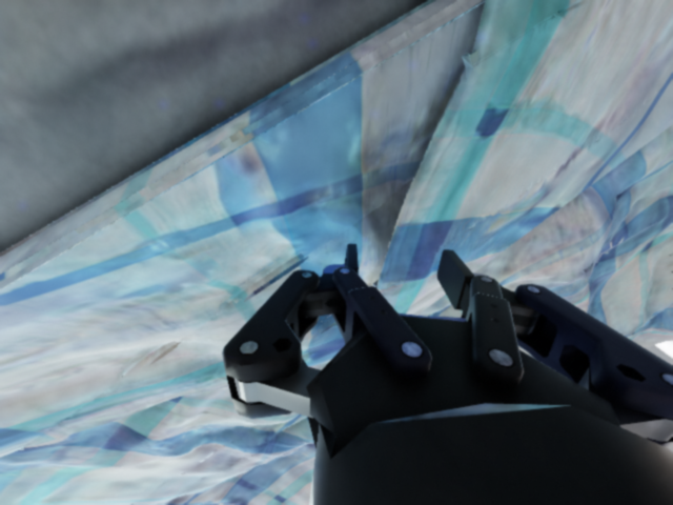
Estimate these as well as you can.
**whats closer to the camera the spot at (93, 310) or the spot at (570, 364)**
spot at (570, 364)

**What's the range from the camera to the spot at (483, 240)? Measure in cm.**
20.2

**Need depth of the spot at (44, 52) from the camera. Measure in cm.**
9.3

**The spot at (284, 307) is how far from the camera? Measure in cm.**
9.6

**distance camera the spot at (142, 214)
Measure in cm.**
11.1

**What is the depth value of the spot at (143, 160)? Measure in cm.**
12.7

